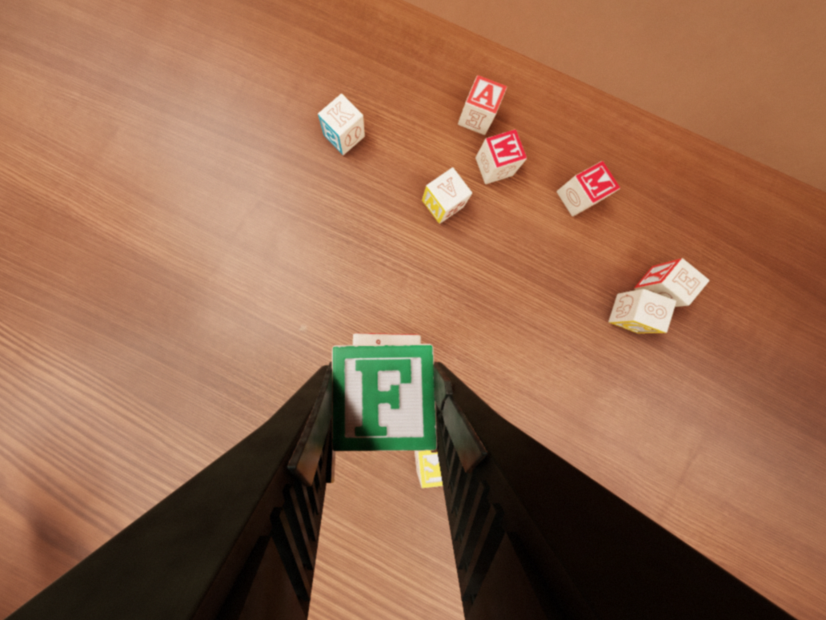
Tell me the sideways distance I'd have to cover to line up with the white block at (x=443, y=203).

For the white block at (x=443, y=203): 5.7 centimeters to the right.

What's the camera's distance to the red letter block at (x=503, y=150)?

The camera is 27.7 centimeters from the red letter block at (x=503, y=150).

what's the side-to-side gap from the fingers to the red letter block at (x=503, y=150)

Just about 11.2 centimeters to the right.

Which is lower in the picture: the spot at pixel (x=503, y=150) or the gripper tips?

The gripper tips are lower in the picture.

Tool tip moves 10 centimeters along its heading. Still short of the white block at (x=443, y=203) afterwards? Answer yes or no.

Yes

